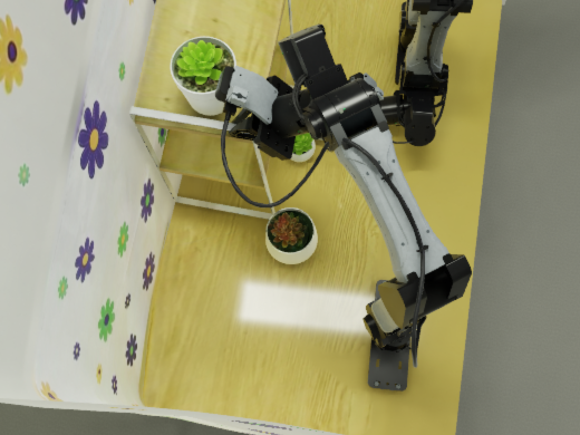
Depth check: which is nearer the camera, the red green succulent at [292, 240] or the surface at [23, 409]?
The red green succulent at [292, 240] is the nearer one.
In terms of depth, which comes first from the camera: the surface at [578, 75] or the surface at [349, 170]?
Pretty sure it's the surface at [349, 170].
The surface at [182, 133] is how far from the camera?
118 cm or so.
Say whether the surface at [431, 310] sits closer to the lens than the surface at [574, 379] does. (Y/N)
Y
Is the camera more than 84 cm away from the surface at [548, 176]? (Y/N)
Y
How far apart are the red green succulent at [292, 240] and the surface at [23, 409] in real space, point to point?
118 cm or so.
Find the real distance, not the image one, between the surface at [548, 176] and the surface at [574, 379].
Around 63 cm.
